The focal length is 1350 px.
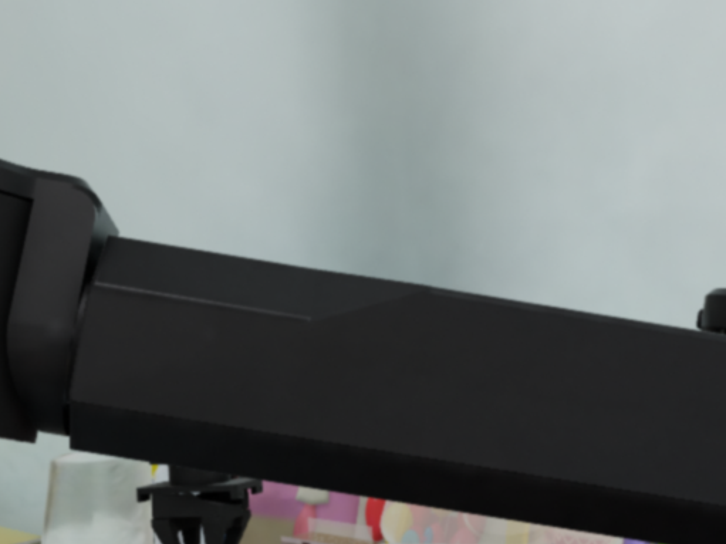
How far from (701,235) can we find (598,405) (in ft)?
2.284

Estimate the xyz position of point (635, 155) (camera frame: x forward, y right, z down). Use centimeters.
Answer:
(121.4, 24.6, -10.5)

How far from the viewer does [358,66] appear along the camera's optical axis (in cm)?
145.5

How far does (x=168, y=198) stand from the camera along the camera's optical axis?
1.714 m

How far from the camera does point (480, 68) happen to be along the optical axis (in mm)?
1334

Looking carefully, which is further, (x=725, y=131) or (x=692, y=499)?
(x=725, y=131)

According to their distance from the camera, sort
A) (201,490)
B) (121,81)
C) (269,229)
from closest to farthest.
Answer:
1. (201,490)
2. (269,229)
3. (121,81)

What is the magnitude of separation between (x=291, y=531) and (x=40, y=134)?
2.448 feet

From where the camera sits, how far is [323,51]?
4.896 ft

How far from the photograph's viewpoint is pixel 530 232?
51.38 inches

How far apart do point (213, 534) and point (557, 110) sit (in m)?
0.505

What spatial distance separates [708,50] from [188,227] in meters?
0.756

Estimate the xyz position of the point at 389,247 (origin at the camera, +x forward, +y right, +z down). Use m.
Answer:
(1.441, 0.029, -0.026)

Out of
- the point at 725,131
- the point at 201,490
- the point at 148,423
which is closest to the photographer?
the point at 148,423

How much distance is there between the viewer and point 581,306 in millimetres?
1269

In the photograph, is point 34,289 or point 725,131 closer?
point 34,289

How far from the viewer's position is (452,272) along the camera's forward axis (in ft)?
4.529

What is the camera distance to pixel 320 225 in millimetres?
1516

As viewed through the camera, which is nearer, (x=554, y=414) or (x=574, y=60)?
(x=554, y=414)

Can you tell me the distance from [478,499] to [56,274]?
0.183 meters

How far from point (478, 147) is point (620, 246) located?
7.57 inches

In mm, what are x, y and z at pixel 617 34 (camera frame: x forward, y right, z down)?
(1217, 231, -215)

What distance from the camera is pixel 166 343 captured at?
506mm
